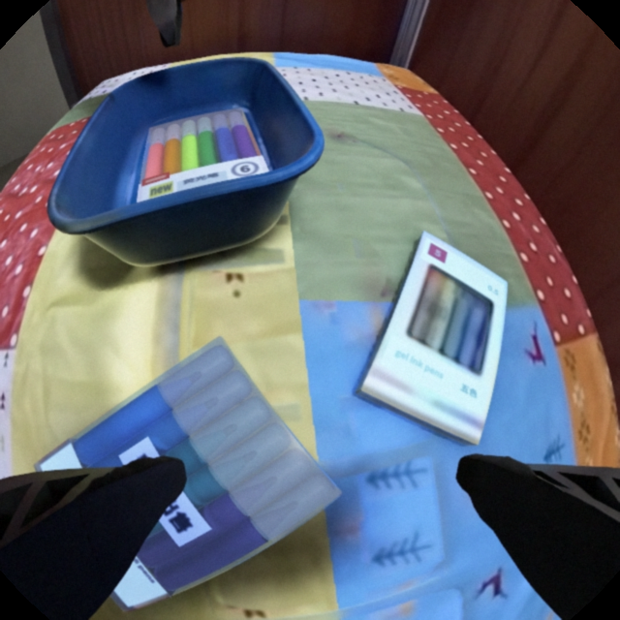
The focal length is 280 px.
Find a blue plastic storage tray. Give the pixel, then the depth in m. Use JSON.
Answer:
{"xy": [110, 146], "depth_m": 0.167}

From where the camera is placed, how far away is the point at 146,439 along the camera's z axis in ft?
0.331

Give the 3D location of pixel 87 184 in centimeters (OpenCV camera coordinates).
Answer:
(-15.3, -8.6, 13.5)

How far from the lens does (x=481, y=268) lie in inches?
6.82

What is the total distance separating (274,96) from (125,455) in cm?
26.7

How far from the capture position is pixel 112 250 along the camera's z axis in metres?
0.128

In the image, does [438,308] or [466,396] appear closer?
[466,396]

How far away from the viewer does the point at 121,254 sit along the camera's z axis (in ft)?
0.437

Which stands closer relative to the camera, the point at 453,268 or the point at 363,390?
the point at 363,390

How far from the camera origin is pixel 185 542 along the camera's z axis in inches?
3.26

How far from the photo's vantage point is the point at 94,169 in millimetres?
144

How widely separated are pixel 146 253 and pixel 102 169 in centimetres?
10.4

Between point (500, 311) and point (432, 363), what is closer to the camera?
point (432, 363)

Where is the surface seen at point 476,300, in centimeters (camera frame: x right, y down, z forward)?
(11.1, -0.6, 16.4)

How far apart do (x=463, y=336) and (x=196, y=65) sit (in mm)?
350

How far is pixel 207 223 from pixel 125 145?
0.176 m

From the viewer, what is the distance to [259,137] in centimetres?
22.1

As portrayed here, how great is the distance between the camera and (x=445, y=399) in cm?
13.1
